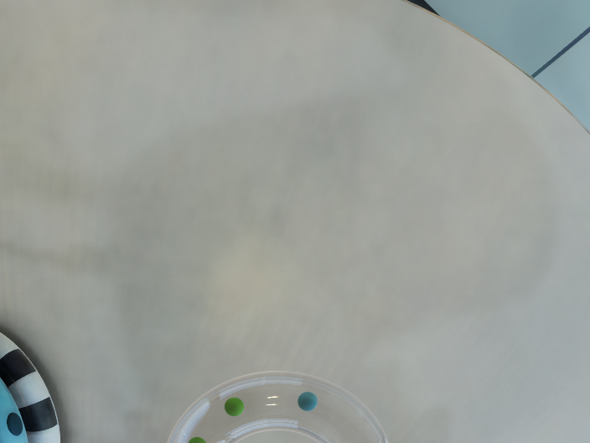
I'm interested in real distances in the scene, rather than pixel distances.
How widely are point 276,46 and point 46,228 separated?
0.151 meters

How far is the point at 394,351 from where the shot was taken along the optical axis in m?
0.198

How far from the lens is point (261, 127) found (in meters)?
0.207

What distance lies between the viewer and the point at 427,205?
0.682 ft

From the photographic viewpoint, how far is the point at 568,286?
0.208m

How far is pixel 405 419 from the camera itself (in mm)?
194

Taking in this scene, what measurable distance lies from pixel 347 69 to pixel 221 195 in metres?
0.092

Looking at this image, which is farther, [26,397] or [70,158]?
[70,158]

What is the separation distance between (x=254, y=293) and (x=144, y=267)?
0.053 m

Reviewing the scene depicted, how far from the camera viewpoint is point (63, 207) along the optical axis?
196 millimetres

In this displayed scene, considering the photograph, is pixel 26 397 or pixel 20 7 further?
pixel 20 7

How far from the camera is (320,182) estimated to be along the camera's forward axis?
206 millimetres

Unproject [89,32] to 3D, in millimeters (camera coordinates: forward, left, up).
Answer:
(209, 115, 106)

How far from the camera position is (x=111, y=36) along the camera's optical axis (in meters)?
0.209

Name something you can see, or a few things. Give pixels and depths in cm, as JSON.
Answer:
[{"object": "clear ring", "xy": [358, 435], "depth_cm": 13.0}]

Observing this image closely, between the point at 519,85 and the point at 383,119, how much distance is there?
3.56 inches

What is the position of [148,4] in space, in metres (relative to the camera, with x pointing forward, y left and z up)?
(0.213, 0.081, 0.121)
